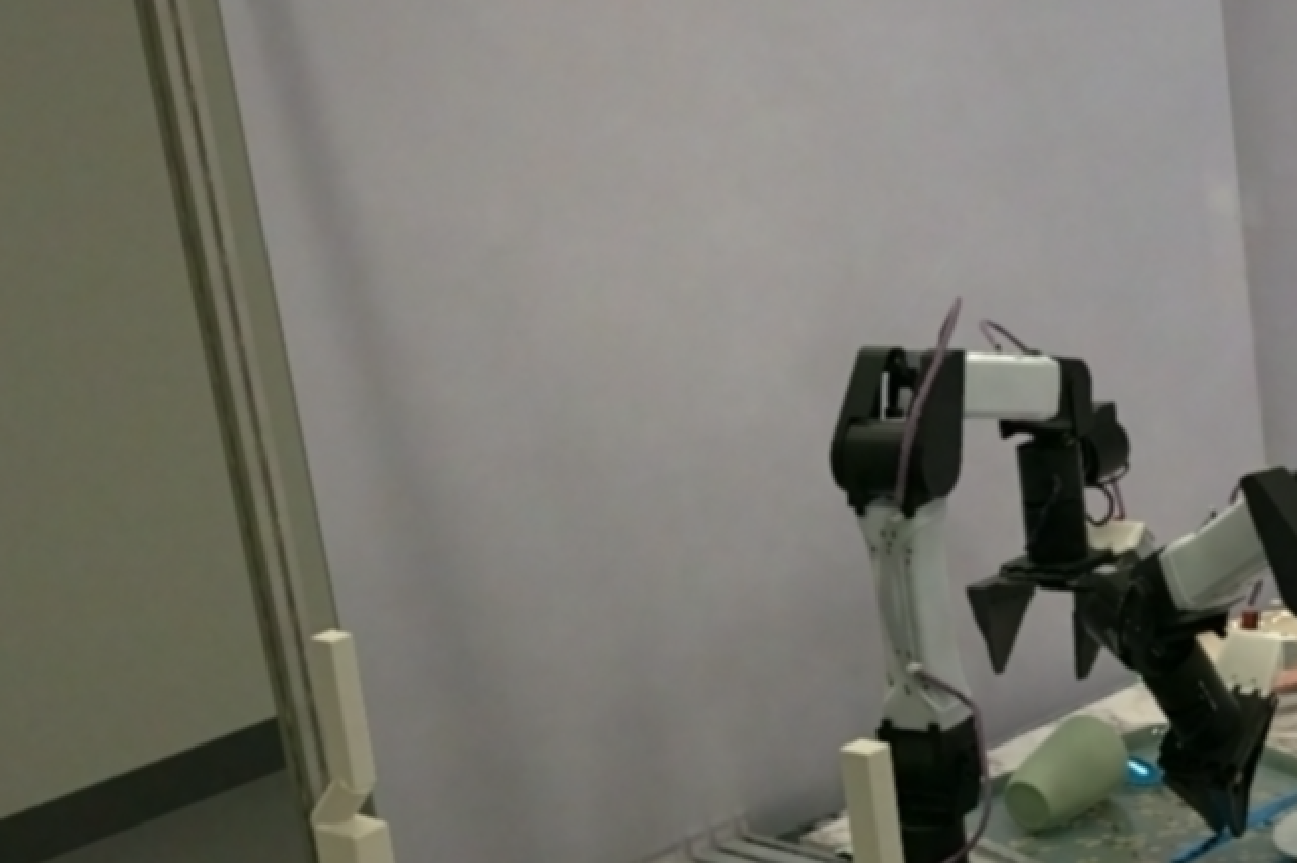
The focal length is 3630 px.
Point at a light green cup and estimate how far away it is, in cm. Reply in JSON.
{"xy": [1075, 766], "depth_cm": 319.7}
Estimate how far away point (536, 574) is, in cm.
310.8
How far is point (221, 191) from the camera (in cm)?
285.6
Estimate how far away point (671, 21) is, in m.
3.16
